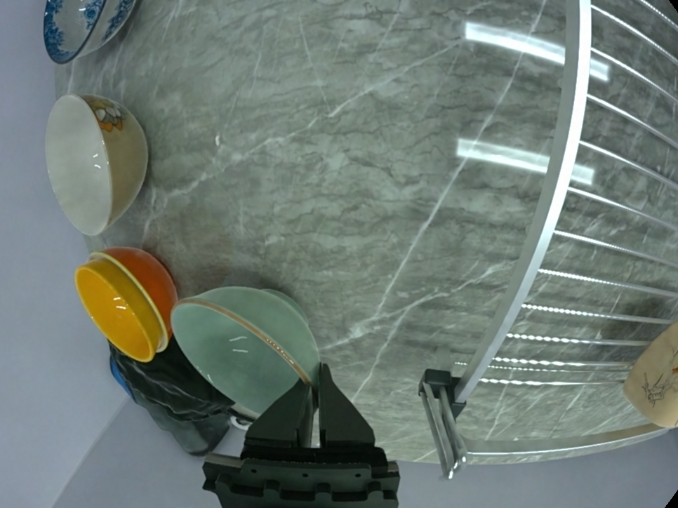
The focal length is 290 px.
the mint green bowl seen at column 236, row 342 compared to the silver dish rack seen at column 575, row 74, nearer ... The silver dish rack.
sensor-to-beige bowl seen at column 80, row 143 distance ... 0.175 meters.
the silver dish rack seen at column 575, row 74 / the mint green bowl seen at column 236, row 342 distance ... 0.273 meters.
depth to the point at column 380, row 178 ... 0.174 meters.
